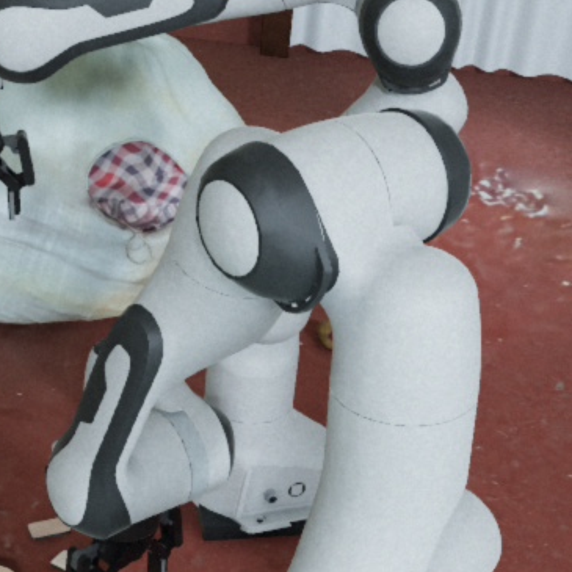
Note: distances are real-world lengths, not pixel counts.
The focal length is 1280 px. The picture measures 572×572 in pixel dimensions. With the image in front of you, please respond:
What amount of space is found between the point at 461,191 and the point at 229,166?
187 mm

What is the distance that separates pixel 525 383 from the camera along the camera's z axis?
78.04 inches

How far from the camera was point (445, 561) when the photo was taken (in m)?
1.003

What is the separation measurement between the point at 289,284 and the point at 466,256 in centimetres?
150.5

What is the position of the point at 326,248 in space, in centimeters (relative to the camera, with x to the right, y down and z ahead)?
(2.8, -2.5, 86.7)

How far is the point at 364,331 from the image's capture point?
88.1 cm

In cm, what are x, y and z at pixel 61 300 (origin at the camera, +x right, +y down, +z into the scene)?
(-33.2, 2.2, 192.7)

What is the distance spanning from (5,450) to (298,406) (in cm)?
42.2

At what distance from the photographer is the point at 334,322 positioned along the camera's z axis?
908 mm

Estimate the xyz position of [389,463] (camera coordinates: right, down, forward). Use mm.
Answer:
(74, 126, 906)

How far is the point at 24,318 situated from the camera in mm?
1947

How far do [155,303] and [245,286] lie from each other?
181 millimetres

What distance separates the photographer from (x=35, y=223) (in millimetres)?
1865

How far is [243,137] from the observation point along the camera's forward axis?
3.260 feet

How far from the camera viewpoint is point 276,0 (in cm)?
135.0

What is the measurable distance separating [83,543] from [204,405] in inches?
16.97

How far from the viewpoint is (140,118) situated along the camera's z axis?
1899 mm
